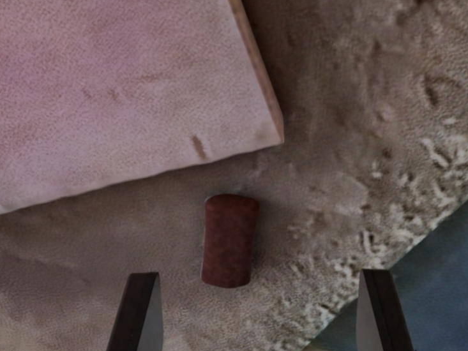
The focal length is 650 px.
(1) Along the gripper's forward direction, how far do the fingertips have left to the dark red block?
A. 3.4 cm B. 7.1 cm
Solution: B
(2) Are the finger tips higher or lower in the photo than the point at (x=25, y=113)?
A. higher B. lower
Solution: B
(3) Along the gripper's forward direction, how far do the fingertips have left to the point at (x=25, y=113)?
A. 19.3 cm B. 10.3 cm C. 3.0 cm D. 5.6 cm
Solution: D
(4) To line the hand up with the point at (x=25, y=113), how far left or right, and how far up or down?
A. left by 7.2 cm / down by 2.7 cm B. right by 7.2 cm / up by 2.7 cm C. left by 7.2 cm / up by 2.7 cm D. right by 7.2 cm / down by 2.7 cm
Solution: C
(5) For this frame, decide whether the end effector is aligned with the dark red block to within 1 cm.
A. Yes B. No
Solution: B
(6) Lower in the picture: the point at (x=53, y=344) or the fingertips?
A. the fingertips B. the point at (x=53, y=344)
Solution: B
